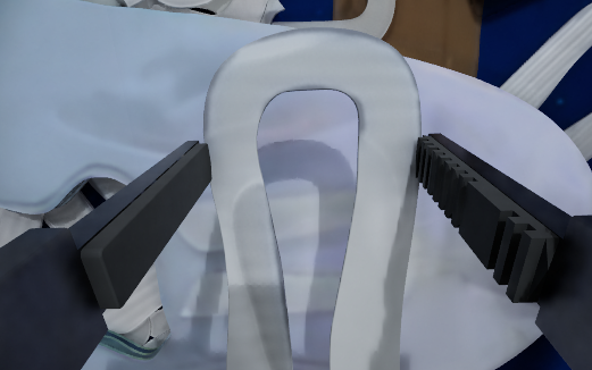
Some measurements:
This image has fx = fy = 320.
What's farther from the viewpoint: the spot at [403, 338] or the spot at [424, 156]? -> The spot at [403, 338] is the more distant one.
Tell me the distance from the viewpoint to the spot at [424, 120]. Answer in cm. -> I'd estimate 15.4 cm.
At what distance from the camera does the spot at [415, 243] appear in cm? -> Somewhere near 16.7 cm.
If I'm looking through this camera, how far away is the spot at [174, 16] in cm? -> I'd estimate 14.8 cm.
